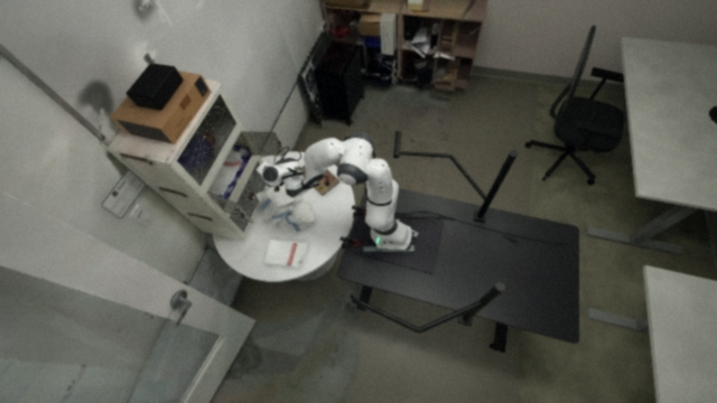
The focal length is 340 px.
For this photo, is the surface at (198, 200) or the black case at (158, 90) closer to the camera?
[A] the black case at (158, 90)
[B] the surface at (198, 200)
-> A
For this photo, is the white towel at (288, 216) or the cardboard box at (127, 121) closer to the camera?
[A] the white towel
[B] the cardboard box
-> B
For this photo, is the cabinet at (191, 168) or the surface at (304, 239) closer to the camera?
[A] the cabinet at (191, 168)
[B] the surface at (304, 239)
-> A
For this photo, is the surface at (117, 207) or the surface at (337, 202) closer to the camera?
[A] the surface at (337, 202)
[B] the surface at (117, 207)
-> B
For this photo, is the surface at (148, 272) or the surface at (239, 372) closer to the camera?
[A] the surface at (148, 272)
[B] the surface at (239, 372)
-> A
